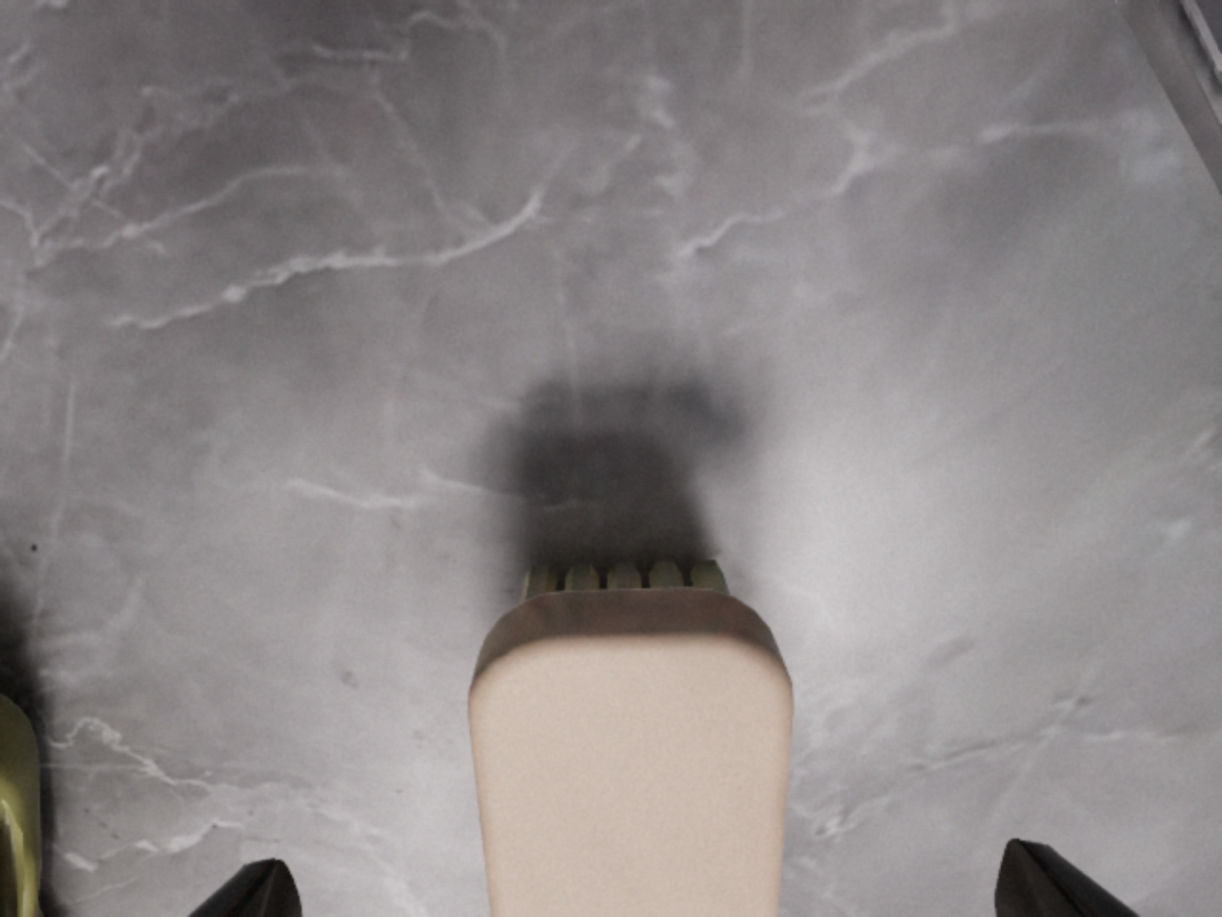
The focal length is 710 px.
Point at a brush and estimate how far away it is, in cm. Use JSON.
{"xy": [653, 721], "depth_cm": 11.9}
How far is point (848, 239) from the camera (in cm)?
13.2
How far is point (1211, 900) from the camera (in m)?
0.192
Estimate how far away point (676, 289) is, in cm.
13.4
